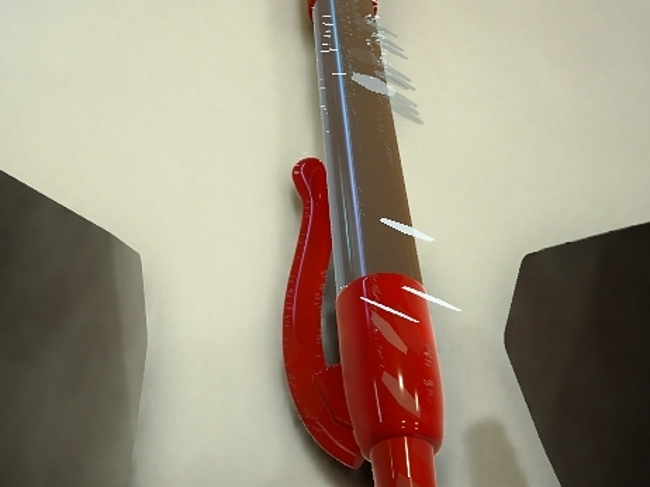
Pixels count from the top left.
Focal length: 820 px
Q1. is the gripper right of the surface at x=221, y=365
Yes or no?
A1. Yes

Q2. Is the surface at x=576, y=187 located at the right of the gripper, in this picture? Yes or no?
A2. Yes

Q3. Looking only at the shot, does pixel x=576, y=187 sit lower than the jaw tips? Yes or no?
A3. No

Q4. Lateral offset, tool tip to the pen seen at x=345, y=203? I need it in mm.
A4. Right: 4 millimeters

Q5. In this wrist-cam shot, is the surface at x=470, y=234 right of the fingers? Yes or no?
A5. Yes

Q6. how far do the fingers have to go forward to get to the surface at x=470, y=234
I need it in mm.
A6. 26 millimeters

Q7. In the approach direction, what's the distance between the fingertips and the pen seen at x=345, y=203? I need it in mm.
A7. 20 millimeters

